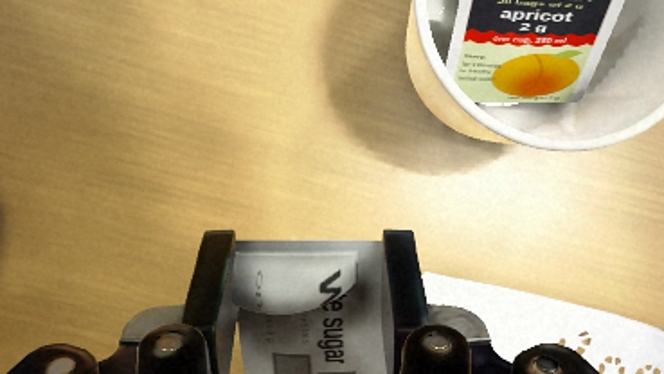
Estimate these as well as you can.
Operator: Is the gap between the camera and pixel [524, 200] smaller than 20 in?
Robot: Yep
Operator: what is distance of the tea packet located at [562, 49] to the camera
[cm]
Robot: It's about 28.7 cm away.
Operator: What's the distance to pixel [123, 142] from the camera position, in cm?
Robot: Its depth is about 32.3 cm.
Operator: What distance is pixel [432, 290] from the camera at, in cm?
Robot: Close to 32.5 cm.
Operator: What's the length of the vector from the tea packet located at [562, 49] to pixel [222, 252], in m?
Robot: 0.170 m
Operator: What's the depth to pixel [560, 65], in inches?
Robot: Approximately 11.6 in.
